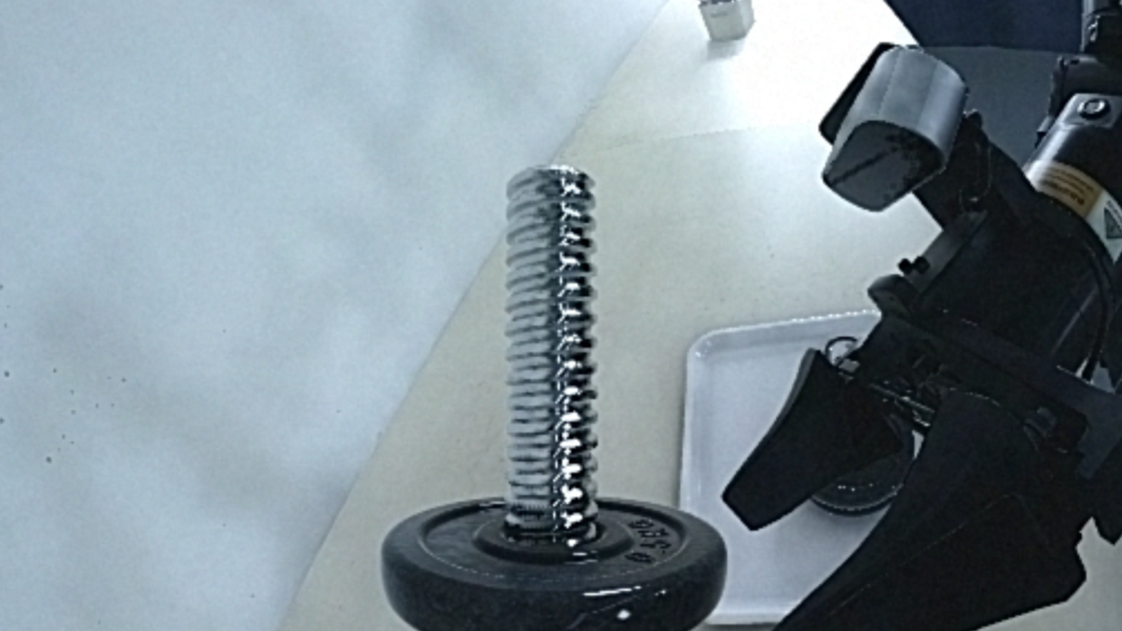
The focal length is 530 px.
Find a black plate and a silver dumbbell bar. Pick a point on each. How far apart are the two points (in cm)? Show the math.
Black plate: at (612, 603), depth ≈ 9.3 cm
Silver dumbbell bar: at (552, 431), depth ≈ 12.5 cm
Offset across the image ≈ 3.1 cm
Depth offset = 12.5 - 9.3 = 3.2 cm
Total distance = √(offset across the image² + depth offset²) = √(3.1² + 3.2²) = 4.5 cm
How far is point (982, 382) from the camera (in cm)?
10.1
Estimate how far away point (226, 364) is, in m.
0.412
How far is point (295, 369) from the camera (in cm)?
47.8
